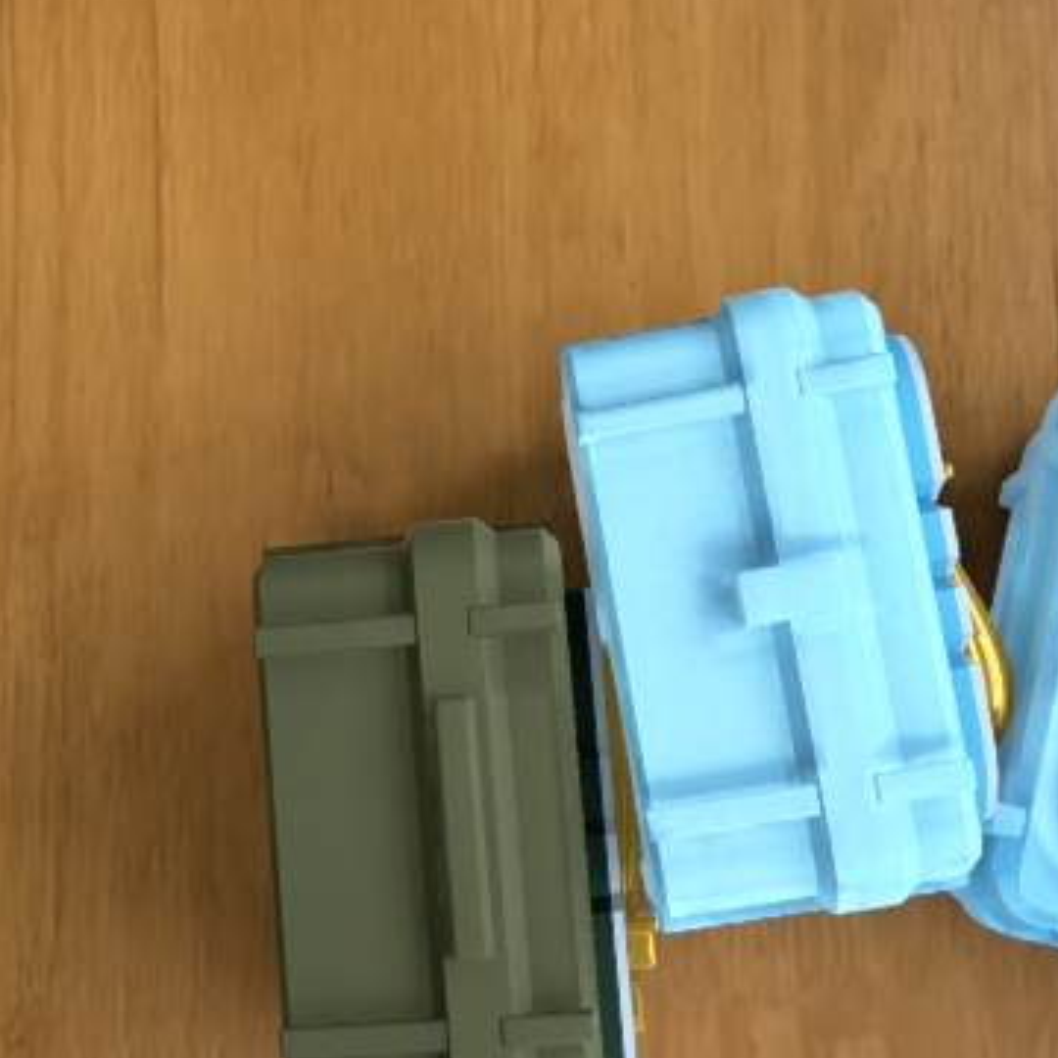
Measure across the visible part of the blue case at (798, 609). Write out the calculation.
Real size ≈ 9.4 cm
Endpoints: (743, 294), (851, 910)
Size in the image = √((851 - 743)² + (910 - 294)²) = 625 px
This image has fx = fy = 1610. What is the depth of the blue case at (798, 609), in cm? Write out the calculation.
Distance = focal length × real size / size in the image = 1610 × 9.4 / 625 = 24.2 cm
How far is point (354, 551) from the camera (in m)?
0.255
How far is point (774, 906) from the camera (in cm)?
25.1
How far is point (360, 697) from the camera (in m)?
0.249
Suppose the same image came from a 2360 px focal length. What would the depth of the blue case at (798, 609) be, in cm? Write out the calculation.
Distance = focal length × real size / size in the image = 2360 × 9.4 / 625 = 35.5 cm
